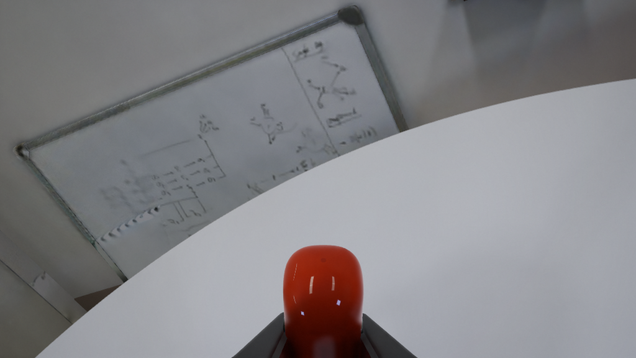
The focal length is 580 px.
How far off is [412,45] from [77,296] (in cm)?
126.5

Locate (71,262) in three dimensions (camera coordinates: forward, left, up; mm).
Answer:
(1670, 710, -240)

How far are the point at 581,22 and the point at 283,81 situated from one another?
0.597 meters

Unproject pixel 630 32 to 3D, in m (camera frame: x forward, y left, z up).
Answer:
(1.122, -0.603, 0.284)

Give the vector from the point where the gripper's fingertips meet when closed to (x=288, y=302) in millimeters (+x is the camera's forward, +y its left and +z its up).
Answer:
(-31, 5, 12)

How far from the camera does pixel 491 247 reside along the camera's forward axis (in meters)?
0.353

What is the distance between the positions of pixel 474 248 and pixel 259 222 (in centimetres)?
19.0

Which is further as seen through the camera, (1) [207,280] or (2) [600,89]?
(1) [207,280]

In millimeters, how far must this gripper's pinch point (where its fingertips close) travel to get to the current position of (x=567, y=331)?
215

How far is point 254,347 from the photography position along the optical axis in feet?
0.284

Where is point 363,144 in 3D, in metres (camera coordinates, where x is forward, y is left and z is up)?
(1.287, -0.101, 0.076)

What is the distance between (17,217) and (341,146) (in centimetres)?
92.6

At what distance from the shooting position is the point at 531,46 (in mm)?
1156

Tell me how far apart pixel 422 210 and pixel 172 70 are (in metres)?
0.962

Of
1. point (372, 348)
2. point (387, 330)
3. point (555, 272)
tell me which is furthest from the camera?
point (387, 330)

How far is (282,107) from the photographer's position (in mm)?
1258

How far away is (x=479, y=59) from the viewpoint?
1181mm

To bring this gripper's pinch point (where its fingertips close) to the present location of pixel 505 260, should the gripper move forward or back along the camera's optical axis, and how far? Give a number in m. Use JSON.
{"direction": "forward", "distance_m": 0.220}

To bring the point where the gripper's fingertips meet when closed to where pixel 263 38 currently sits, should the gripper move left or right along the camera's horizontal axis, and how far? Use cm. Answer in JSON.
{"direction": "left", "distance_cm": 11.3}

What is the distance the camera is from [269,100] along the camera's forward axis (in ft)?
4.111

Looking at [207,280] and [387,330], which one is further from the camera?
[207,280]

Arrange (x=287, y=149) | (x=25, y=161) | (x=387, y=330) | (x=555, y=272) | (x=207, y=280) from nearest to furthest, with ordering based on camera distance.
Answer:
1. (x=555, y=272)
2. (x=387, y=330)
3. (x=207, y=280)
4. (x=287, y=149)
5. (x=25, y=161)

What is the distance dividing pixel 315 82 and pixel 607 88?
84.1 centimetres

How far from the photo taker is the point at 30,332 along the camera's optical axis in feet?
5.229

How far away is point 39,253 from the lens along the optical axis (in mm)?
1656

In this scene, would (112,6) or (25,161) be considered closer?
(112,6)

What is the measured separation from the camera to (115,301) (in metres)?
0.490
